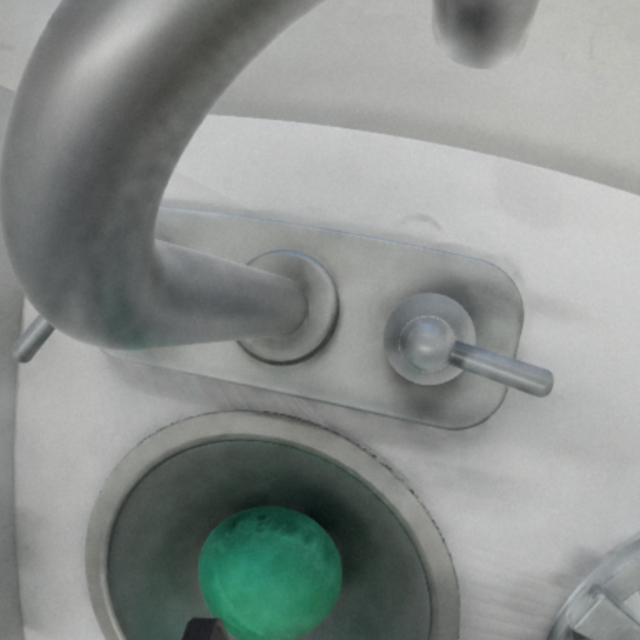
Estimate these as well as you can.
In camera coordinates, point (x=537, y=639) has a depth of 19.0 centimeters.
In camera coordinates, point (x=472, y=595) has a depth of 19.5 centimeters.
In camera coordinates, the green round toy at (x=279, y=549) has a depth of 21.8 centimeters.
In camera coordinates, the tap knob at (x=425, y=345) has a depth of 13.3 centimeters.
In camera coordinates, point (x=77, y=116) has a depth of 4.6 centimeters.
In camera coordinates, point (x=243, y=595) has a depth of 20.5 centimeters.
